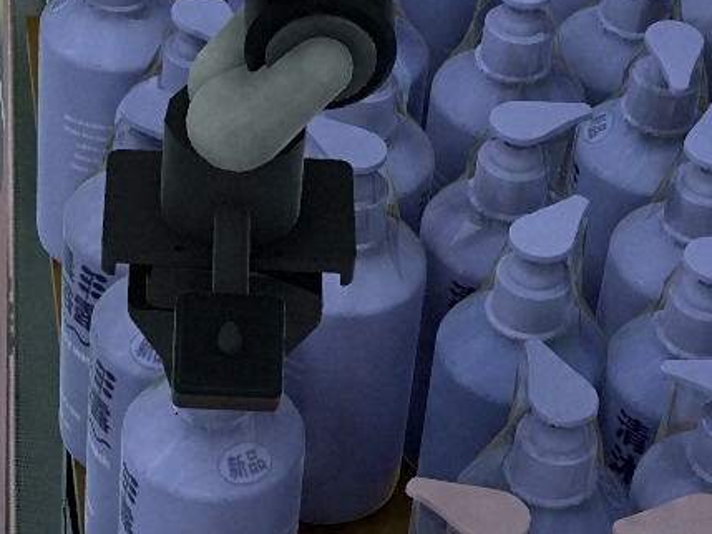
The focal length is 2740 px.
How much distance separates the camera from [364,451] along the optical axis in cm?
135.9

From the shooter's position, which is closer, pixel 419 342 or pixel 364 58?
pixel 364 58

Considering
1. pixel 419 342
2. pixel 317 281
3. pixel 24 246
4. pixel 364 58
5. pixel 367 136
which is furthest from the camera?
pixel 24 246

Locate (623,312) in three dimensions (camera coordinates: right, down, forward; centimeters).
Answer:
(13.0, 2.2, 134.1)

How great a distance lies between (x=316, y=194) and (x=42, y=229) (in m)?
0.428

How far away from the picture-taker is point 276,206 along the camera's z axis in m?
1.086

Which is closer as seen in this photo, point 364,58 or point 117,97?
point 364,58

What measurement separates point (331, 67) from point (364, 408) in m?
0.352

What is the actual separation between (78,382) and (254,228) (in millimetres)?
306

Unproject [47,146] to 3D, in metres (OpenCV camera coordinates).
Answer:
(-0.167, -0.065, 1.477)

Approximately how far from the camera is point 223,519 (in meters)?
1.183

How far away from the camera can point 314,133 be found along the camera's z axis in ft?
4.212

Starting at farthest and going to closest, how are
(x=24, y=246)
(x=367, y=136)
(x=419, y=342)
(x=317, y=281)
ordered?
(x=24, y=246), (x=419, y=342), (x=367, y=136), (x=317, y=281)

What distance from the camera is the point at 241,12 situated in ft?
3.526

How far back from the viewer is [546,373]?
117.3 cm

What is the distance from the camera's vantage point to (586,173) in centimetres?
139.7

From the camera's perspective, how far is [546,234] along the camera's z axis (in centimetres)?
124.2

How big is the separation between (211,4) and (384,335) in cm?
18.9

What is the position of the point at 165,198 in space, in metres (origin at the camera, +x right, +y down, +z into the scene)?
(-0.077, -0.028, 1.097)

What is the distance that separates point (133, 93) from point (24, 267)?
22.37 inches

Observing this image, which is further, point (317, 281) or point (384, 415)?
point (384, 415)

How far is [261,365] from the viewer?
1.035 meters
